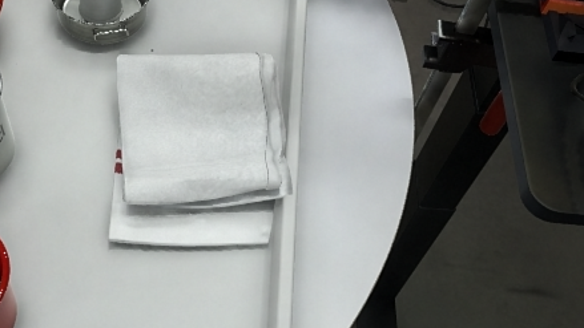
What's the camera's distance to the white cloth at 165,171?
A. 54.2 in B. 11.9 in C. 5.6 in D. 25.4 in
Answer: D. 25.4 in
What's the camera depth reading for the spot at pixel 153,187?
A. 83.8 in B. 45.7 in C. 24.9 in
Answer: C. 24.9 in
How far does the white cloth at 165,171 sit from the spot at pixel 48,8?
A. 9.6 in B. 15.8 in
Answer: A. 9.6 in
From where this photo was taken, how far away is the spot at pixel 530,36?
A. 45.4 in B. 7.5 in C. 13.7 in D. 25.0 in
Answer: D. 25.0 in
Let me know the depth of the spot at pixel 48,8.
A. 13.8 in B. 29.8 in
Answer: B. 29.8 in
